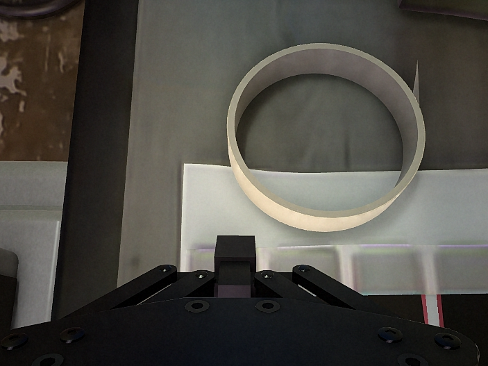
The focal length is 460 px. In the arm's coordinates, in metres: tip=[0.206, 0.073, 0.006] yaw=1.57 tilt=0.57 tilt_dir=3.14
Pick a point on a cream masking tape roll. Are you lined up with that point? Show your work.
Cream masking tape roll: at (382, 83)
Where the gripper would land: (238, 270)
Offset right in the picture ≈ 0.066 m
Offset up in the picture ≈ 0.085 m
Picture right, in the arm's axes = (cos(yaw), sin(yaw)) = (cos(1.57), sin(1.57)) = (0.001, 1.000)
Picture up, in the arm's axes = (-sin(yaw), cos(yaw)) = (-1.000, 0.001)
Move = offset right * picture right + offset up * picture up = 0.066 * (0.001, 1.000) + 0.085 * (-1.000, 0.001) = (-0.085, 0.066) m
New position = tip + move = (0.206, 0.073) + (-0.085, 0.066) = (0.121, 0.139) m
Distance to move = sqrt((-0.085)^2 + 0.066^2) = 0.108 m
Lined up (within 0.02 m)? 0.108 >= 0.02, so no
